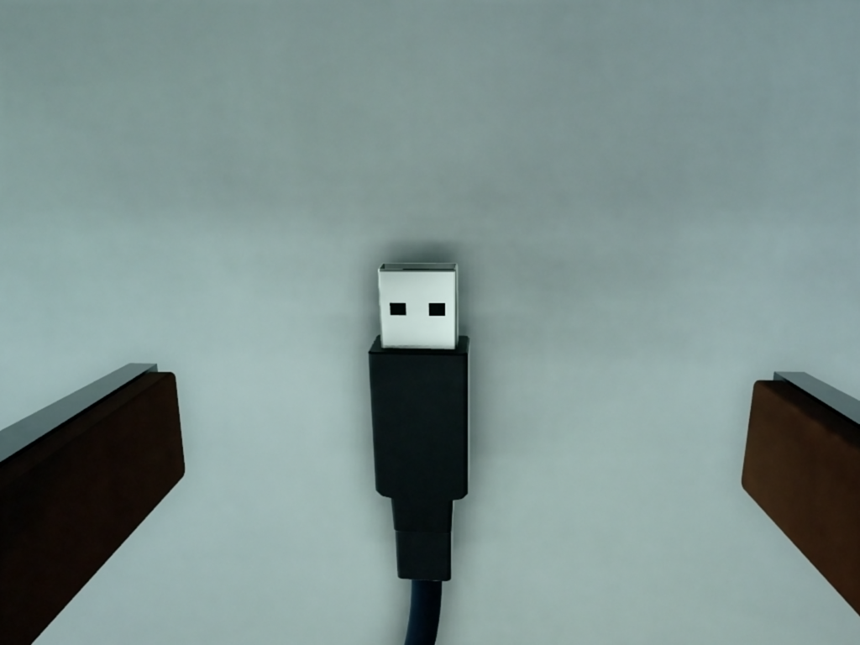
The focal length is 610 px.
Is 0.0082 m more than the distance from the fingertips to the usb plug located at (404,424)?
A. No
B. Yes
A
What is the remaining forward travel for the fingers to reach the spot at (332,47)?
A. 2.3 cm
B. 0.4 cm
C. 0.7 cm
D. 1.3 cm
A
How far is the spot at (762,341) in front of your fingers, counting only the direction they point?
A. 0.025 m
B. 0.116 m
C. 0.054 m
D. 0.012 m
A
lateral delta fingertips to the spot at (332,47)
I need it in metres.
0.019 m left
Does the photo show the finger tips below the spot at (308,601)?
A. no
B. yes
A
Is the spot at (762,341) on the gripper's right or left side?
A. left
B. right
B
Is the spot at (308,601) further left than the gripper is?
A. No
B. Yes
B
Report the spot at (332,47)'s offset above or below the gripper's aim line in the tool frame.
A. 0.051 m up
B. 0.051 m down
A
